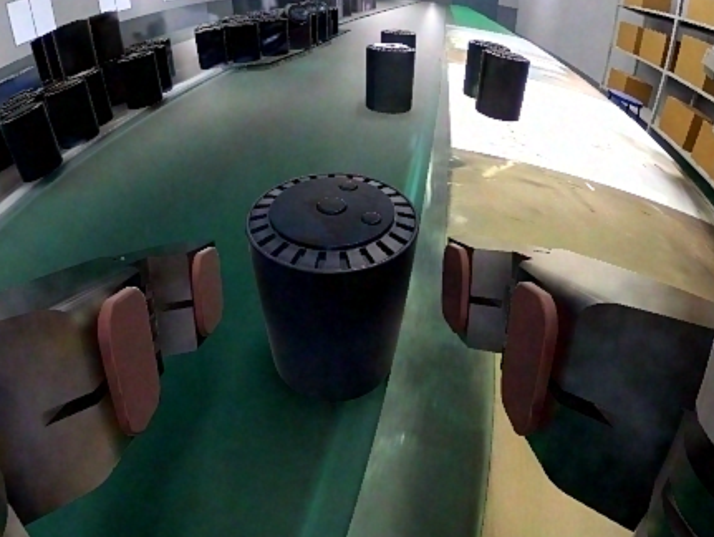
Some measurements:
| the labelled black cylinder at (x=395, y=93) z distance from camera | 42.2cm |
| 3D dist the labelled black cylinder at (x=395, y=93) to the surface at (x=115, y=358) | 44.1cm |
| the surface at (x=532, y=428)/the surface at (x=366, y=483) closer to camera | the surface at (x=532, y=428) |
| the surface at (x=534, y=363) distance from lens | 6.3cm |
